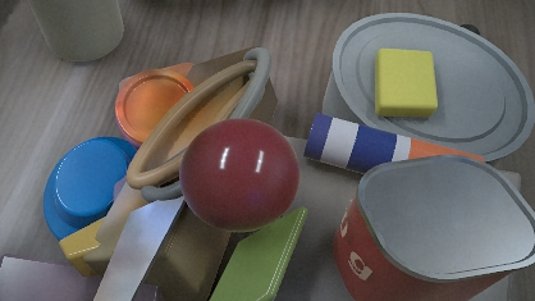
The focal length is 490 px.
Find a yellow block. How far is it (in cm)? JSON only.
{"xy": [401, 89], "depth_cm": 29.3}
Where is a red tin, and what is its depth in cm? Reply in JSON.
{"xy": [415, 205], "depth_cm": 20.1}
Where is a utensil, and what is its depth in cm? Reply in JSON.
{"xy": [120, 272], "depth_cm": 22.4}
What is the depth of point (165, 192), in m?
0.246
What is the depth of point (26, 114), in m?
0.350
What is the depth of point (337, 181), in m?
0.273
